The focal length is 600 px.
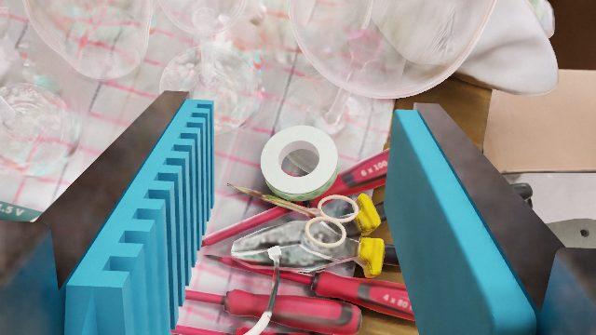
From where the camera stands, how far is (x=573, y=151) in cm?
70.4

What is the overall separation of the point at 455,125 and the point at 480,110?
37.9 cm

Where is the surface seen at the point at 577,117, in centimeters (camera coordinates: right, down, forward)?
(34.4, -6.1, 73.6)

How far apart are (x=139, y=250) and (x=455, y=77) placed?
42.4 cm

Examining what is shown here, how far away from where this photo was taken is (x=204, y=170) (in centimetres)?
7.8

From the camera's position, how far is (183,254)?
0.065 meters

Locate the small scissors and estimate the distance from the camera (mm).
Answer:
[271, 199], 386 mm

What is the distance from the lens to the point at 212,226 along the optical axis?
0.388 meters

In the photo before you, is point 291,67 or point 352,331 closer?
point 352,331

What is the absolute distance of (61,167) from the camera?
0.389m

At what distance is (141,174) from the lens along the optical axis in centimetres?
5.9

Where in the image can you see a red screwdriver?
(309, 310)

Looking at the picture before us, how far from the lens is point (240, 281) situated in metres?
0.380

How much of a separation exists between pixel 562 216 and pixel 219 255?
102.9 cm

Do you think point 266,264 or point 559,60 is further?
point 559,60

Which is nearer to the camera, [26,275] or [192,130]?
[26,275]

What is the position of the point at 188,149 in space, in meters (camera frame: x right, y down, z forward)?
(-0.012, -0.002, 0.067)

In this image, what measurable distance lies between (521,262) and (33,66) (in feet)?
1.371

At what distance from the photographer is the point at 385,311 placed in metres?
0.372
